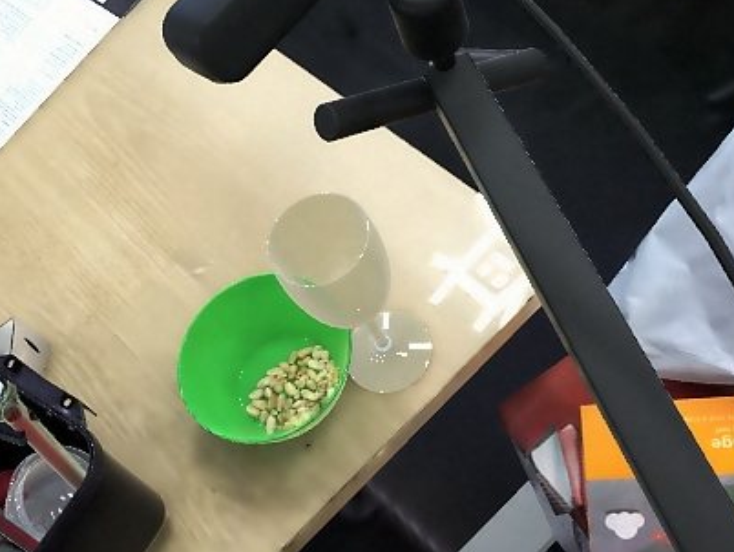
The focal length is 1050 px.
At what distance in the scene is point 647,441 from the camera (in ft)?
1.189

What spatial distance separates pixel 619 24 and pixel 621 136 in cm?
23.8

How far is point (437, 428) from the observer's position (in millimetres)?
1680

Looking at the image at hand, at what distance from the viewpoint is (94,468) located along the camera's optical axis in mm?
763

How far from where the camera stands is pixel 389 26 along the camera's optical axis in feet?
6.873

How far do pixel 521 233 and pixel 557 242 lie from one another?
1.5 centimetres

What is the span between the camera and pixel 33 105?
1.193m

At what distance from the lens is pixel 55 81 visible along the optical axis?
3.939 ft

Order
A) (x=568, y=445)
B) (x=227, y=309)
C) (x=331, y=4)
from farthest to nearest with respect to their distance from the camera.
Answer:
(x=331, y=4) → (x=568, y=445) → (x=227, y=309)

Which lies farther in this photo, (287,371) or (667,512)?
(287,371)

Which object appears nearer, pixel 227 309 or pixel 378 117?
pixel 378 117

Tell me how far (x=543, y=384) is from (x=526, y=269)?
681mm

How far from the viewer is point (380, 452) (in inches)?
34.95

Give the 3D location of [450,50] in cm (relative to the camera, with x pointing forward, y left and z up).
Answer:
(43.6, -3.3, 9.1)

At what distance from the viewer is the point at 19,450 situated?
3.126 ft

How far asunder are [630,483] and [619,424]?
2.039ft

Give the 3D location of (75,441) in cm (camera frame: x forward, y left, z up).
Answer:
(95.8, 27.3, -15.5)
